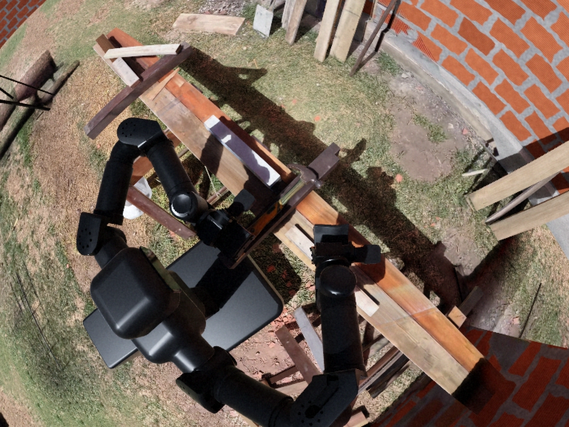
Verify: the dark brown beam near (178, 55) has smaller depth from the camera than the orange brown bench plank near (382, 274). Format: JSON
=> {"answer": false}
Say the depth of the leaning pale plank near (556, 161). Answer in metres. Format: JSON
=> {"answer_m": 1.05}
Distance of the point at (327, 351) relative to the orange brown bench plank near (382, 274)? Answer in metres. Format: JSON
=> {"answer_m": 0.58}
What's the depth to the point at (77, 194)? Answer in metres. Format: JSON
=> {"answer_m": 1.81}
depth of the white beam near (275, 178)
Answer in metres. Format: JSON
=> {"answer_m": 0.99}
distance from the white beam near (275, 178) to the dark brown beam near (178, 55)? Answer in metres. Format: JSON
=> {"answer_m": 0.83}
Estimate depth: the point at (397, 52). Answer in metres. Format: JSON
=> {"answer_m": 1.77}
